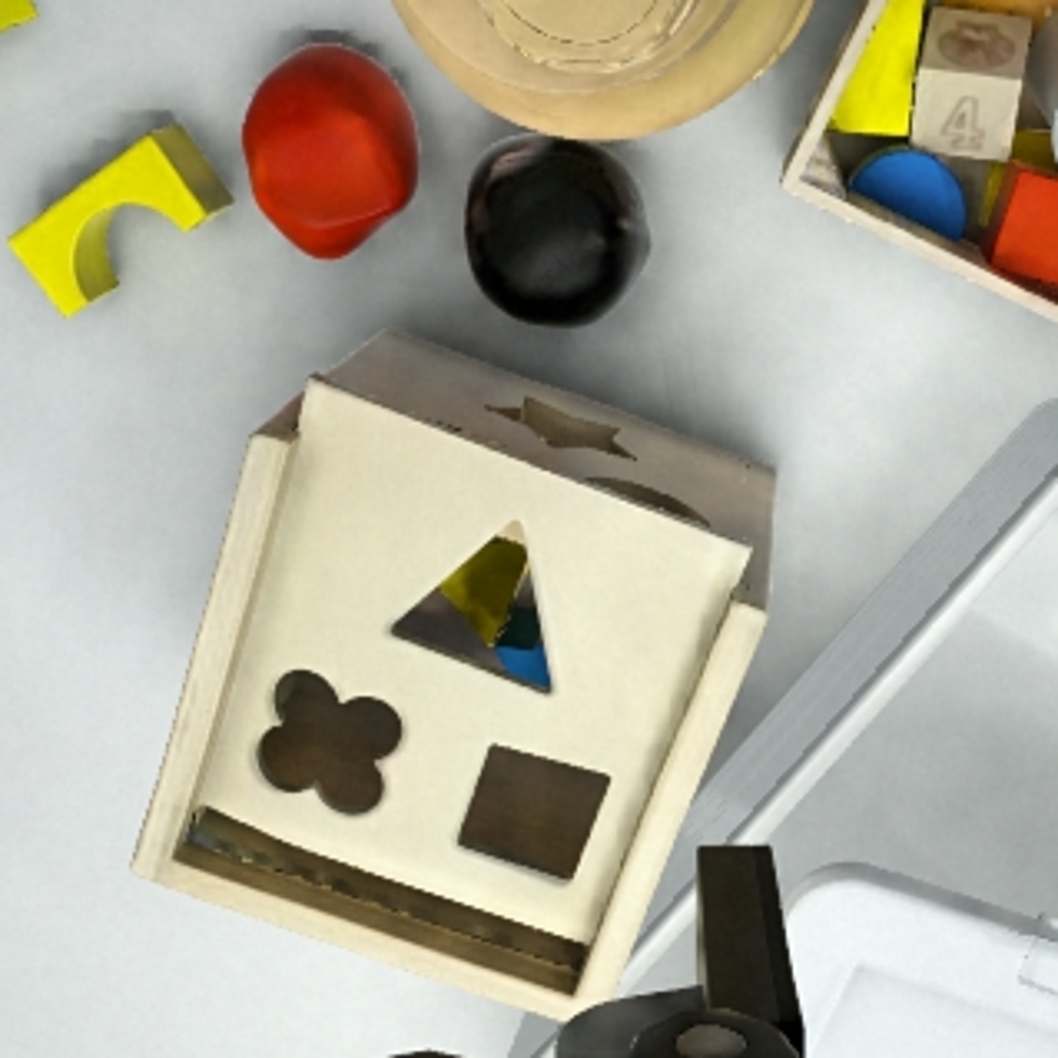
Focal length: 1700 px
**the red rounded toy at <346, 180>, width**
About 5.6 cm.

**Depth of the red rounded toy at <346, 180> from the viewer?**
About 50.3 cm.

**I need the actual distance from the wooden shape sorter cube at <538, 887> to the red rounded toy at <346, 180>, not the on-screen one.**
About 21.5 cm.

